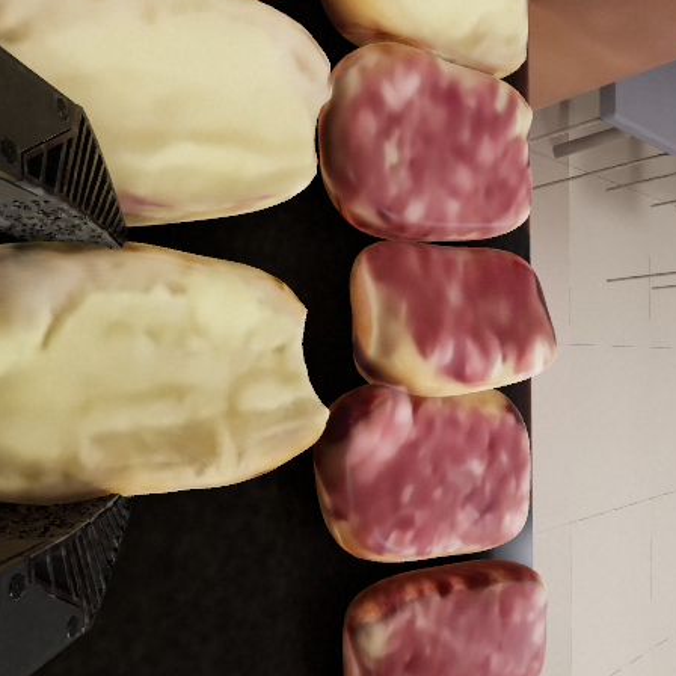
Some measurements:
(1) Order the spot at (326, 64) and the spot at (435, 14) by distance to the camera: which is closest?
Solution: Looks like the spot at (326, 64).
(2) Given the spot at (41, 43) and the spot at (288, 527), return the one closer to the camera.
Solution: The spot at (41, 43) is nearer.
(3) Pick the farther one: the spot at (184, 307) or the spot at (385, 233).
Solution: Looks like the spot at (385, 233).
